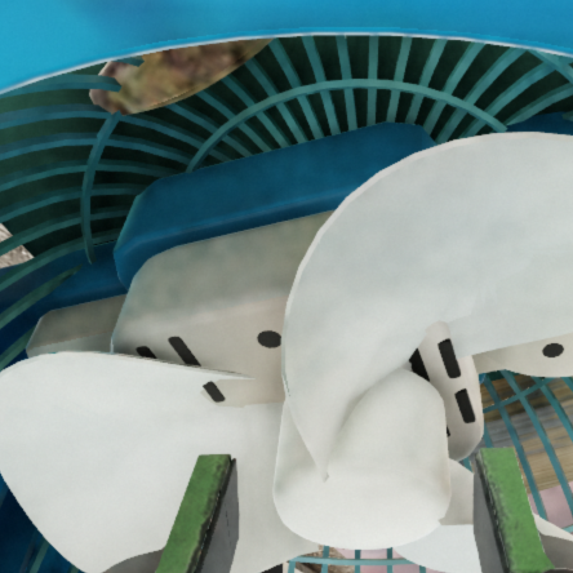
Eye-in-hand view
Input: For alignment with the surface at (158, 516), is a rightward move of the end effector required? Return a boolean.
Output: False
Input: how far till the fingertips are even with the surface at (158, 516)
[inches] Digits only.
Output: 0.9
Input: In its own camera frame, must the tool tip rise or drop to point straight at the surface at (158, 516)?
Output: down
